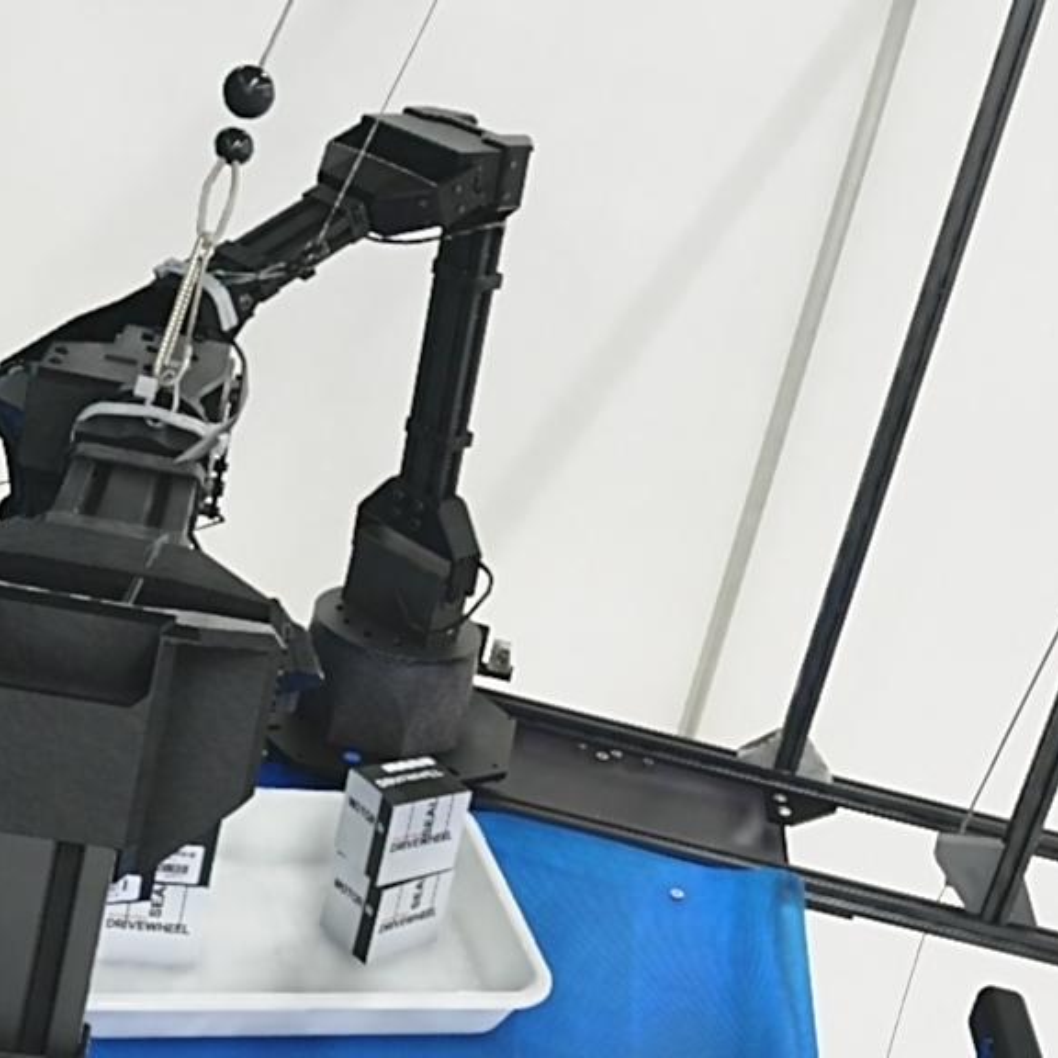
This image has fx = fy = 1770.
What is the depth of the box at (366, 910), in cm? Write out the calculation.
Real size ≈ 7.4 cm
Edge pixels: (323, 904), (440, 921)
Size in pixels = sqrt((440 - 323)^2 + (921 - 904)^2) = 118 px
Distance = focal length * real size / size in pixels = 1770 * 7.4 / 118 = 111.0 cm
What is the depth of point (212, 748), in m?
0.414
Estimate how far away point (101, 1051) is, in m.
0.951
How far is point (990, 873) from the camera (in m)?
1.284
